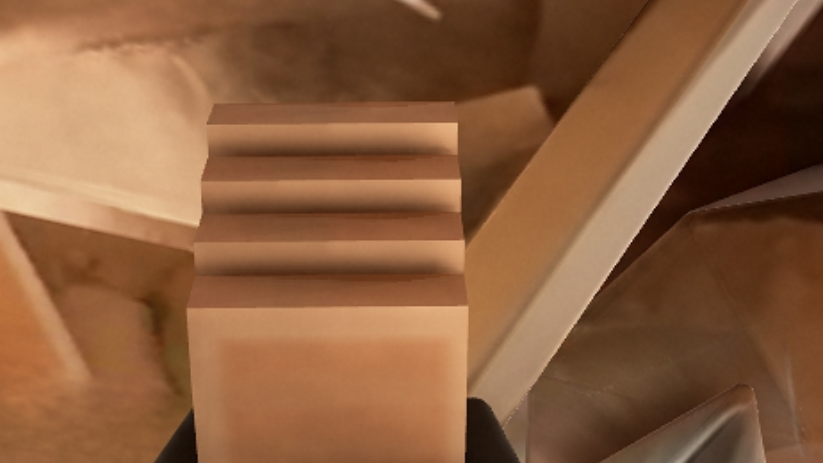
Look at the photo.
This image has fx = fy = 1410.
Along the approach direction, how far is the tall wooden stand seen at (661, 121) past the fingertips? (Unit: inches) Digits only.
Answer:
14.7
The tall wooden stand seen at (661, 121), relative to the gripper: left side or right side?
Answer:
right
